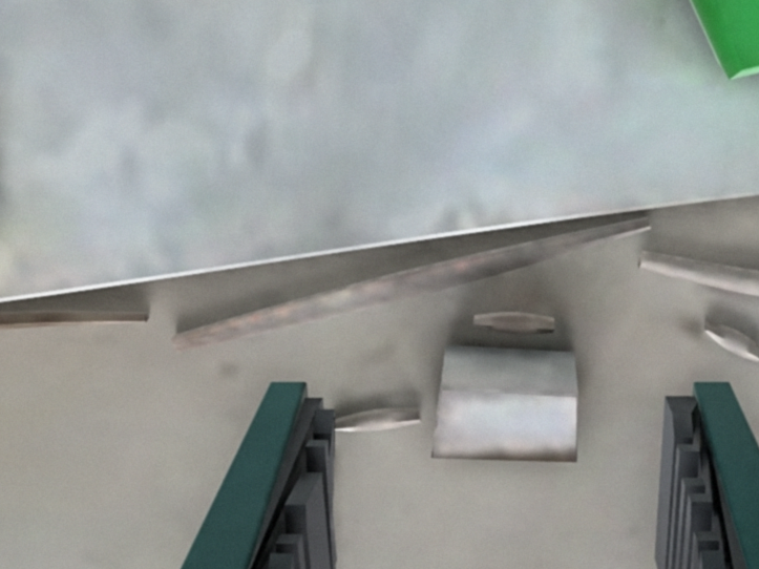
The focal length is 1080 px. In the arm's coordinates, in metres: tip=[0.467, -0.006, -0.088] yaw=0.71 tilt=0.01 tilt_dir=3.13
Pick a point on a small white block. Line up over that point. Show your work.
Small white block: at (526, 423)
Spot straight below the gripper: (501, 433)
Gap right in the picture ≈ 0.003 m
Gap up in the picture ≈ 0.002 m
Picture right, in the arm's axes = (cos(yaw), sin(yaw)) = (cos(0.71), sin(0.71)) = (0.758, 0.652)
Picture up, in the arm's axes = (-sin(yaw), cos(yaw)) = (-0.652, 0.758)
Move = gap right × picture right + gap up × picture up = 0.003 × (0.758, 0.652) + 0.002 × (-0.652, 0.758) = (0.001, 0.003) m
Goal = tip + move = (0.467, -0.006) + (0.001, 0.003) = (0.468, -0.003) m
Distance to move = √(0.001² + 0.003²) = 0.003 m
Lined up to begin with (within 0.02 m)? 0.003 < 0.02, so yes
